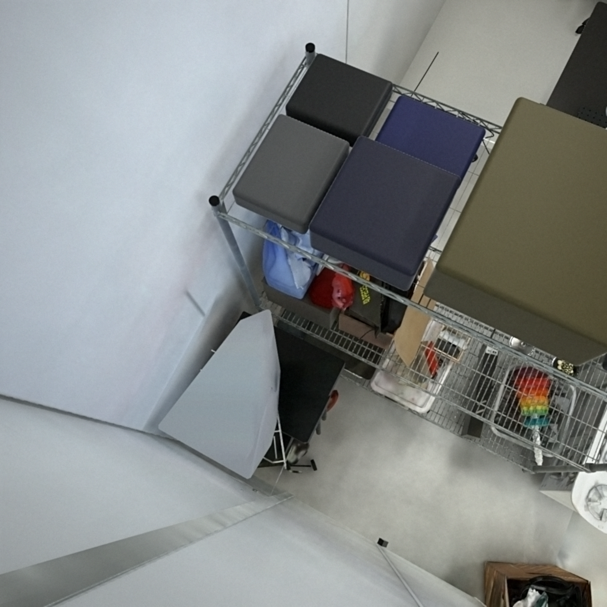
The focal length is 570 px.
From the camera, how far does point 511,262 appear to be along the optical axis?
115.8 centimetres

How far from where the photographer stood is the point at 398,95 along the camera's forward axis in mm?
3335

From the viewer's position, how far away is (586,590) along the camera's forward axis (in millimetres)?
2253

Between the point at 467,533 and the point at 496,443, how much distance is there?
438 millimetres

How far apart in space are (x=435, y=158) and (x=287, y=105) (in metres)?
0.392

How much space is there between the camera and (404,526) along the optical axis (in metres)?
2.651

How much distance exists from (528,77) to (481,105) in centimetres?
33.7

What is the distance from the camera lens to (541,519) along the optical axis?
2633 millimetres

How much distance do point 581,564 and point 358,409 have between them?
119.6 cm

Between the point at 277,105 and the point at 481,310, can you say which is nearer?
the point at 481,310

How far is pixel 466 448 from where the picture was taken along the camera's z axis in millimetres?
2740

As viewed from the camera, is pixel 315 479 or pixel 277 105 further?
pixel 315 479

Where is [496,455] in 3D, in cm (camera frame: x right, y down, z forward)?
(91.4, 72.3, 272.4)

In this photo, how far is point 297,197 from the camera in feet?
4.450

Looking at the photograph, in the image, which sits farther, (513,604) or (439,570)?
(439,570)

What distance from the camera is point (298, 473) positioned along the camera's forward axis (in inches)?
107.89

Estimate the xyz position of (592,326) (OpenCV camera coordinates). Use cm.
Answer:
(55.9, 4.5, 111.2)

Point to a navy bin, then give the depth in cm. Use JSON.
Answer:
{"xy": [359, 225], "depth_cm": 127.3}
